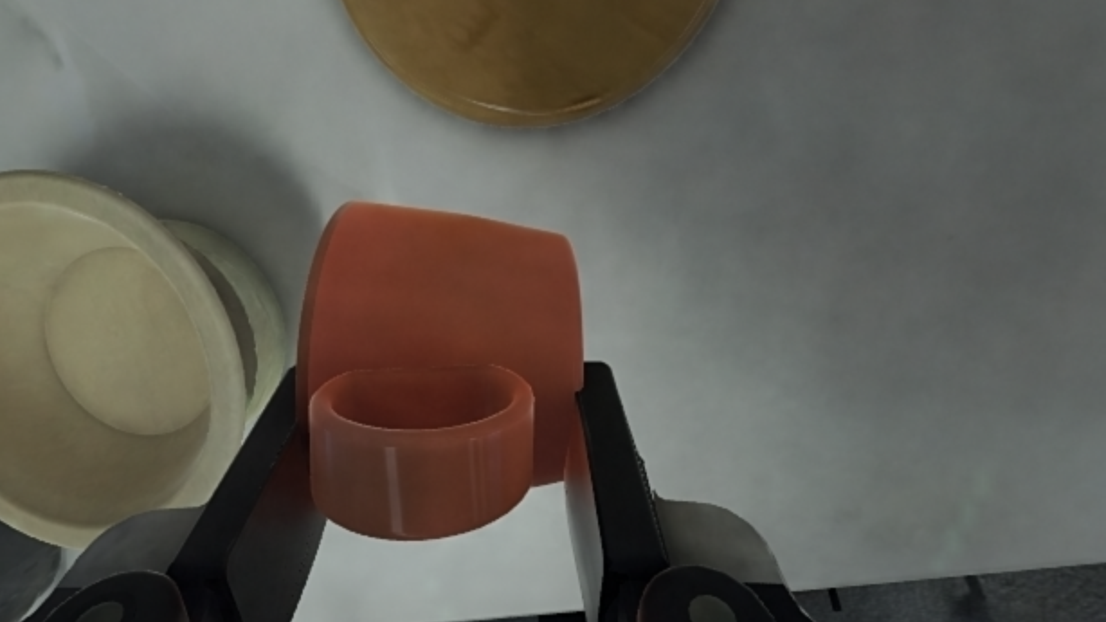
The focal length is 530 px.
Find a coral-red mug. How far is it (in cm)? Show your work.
Position in the image: (492, 361)
Edges: (295, 360), (574, 395)
Span in the image = sqrt((574 - 295)^2 + (395 - 360)^2) = 281 px
Actual span: about 4.0 cm
Distance from the camera = focal length * actual span / span in the image = 530 * 4.0 / 281 = 7.5 cm
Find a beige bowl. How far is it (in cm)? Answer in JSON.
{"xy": [74, 411], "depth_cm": 25.3}
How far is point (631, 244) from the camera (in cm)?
23.3
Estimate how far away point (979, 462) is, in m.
0.230
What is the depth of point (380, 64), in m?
0.233
